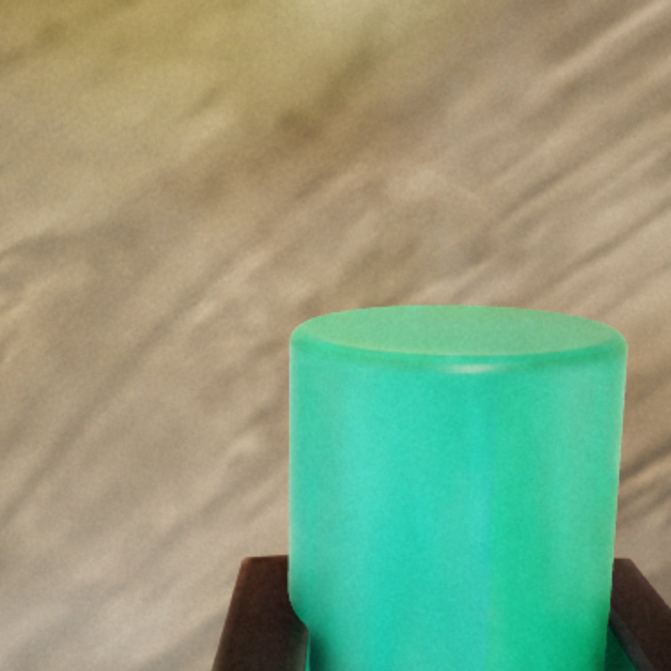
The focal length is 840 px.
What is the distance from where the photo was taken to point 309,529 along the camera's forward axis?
2.69 inches

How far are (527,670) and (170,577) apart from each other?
9.4cm

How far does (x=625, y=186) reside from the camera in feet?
0.440

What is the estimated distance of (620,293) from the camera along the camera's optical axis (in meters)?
0.137

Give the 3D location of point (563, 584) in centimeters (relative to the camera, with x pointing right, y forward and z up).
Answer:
(1.7, 6.4, -1.9)

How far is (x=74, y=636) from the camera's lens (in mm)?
148

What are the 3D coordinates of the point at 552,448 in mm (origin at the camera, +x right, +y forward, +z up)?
(16, 61, -8)

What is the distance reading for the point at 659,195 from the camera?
0.134 meters

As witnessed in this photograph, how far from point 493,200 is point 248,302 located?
1.69 inches

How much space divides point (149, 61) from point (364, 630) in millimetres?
99

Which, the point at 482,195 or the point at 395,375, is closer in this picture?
the point at 395,375

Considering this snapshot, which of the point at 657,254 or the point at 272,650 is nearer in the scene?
the point at 272,650

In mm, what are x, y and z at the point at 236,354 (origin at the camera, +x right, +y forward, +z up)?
(-16, 139, -3)

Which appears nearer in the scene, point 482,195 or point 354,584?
point 354,584

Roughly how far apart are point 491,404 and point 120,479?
98 millimetres

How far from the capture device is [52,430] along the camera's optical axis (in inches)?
5.57

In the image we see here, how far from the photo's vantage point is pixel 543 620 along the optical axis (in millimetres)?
64

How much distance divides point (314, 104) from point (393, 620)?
90mm

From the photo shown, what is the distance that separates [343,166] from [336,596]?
83mm

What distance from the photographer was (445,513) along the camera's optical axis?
0.061 m

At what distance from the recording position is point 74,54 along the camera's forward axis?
0.431 feet
